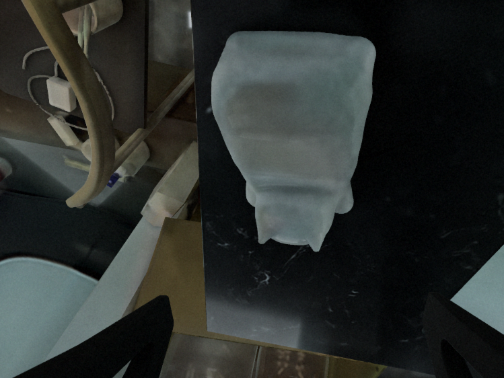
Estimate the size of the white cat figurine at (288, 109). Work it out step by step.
Physical size ~ 14.2 cm
Edge pixels: (274, 240), (298, 31)
Size in the image = sqrt((298 - 274)**2 + (240 - 31)**2) = 210 px
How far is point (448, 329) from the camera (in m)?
0.093
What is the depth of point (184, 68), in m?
1.125
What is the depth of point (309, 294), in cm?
39.8
